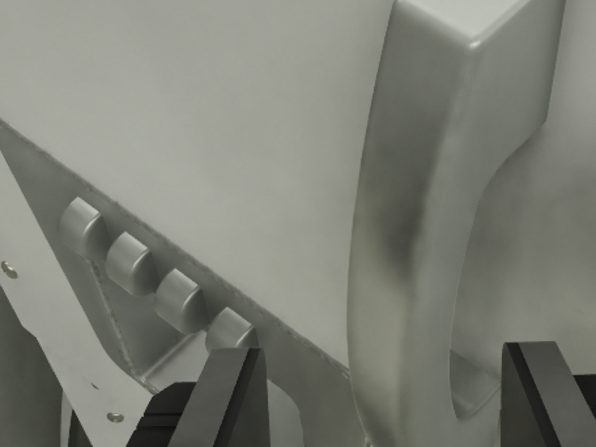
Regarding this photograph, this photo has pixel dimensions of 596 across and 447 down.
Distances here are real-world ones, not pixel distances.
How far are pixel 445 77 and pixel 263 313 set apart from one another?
0.14 meters

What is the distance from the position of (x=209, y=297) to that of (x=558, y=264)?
131 mm

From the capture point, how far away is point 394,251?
145mm

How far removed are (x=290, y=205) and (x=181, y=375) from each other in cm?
18.5

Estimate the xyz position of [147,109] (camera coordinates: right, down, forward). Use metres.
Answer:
(-0.031, -0.023, 0.237)

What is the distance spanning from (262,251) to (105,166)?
0.180ft

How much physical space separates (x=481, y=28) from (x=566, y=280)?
2.29 inches

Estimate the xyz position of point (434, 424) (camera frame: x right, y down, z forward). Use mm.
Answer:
(23, 34, 188)

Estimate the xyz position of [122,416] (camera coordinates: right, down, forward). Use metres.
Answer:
(-0.081, 0.089, 0.522)

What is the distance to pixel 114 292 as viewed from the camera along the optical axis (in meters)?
0.35

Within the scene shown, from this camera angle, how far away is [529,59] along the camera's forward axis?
0.13 metres

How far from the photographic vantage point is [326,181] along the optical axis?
0.20m

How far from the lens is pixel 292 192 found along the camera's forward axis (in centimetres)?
21.5

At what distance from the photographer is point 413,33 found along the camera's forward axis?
0.13m

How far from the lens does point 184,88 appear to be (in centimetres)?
21.8

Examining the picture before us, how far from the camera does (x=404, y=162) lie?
136 mm

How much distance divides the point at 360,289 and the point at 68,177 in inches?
6.27

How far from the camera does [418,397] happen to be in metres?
0.17
